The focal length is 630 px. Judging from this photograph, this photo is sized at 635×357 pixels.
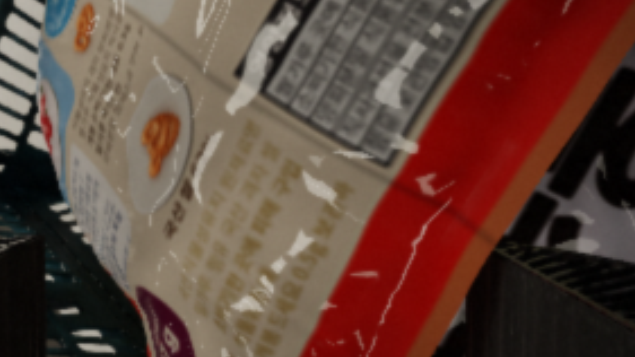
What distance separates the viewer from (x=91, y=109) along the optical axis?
0.159 m

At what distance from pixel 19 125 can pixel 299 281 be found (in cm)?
32.3

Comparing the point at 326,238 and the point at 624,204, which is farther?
the point at 624,204

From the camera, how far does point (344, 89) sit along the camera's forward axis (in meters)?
0.111

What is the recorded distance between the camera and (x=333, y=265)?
11.7cm

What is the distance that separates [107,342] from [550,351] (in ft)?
0.490

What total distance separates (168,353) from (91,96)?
2.70 inches

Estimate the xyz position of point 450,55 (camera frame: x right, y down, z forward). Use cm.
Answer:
(2.2, -2.1, 10.5)

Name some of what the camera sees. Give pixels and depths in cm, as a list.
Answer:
- snack bag [310,89]: 11.2 cm

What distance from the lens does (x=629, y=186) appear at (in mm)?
154

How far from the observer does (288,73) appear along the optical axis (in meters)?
0.114

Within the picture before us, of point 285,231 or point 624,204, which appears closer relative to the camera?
point 285,231

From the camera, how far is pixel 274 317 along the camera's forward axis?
0.402 ft

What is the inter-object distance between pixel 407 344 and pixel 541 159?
0.041m

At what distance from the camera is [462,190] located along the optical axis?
111 mm

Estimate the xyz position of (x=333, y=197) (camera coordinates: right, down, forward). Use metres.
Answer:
(0.003, 0.003, 0.116)

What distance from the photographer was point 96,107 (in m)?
0.158
